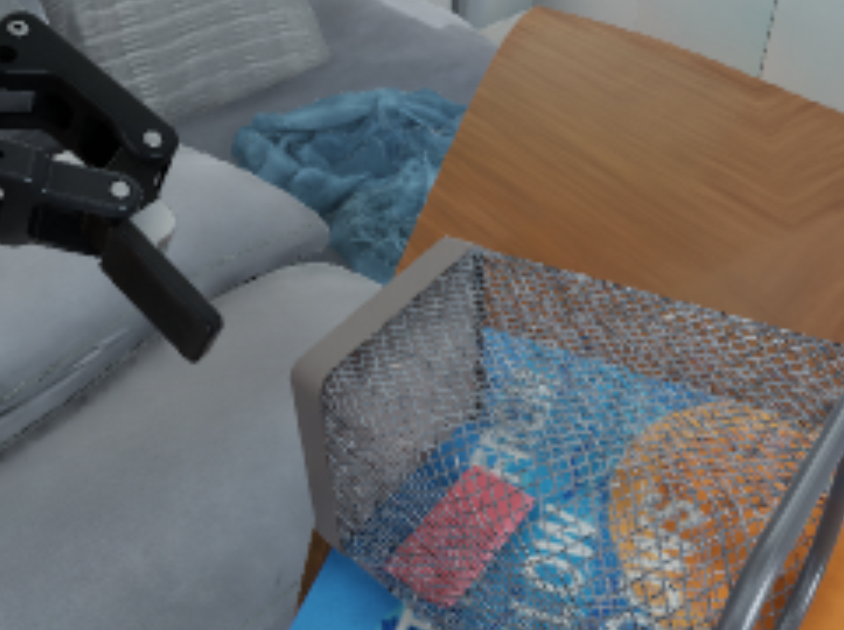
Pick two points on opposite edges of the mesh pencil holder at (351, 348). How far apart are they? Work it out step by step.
Physical span ≈ 16.3 cm
Edge pixels: (299, 357), (808, 611)
Apparent span = √((808 - 299)² + (611 - 357)²) = 569 px
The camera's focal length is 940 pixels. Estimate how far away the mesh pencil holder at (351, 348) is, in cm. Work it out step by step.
Distance from the camera = focal length · physical span / apparent span = 940 · 16.3 / 569 = 26.9 cm
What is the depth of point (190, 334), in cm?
24.3
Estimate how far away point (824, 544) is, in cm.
26.5
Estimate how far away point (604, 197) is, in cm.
50.6
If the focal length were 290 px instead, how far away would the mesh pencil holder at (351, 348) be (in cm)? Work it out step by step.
Distance from the camera = focal length · physical span / apparent span = 290 · 16.3 / 569 = 8.3 cm
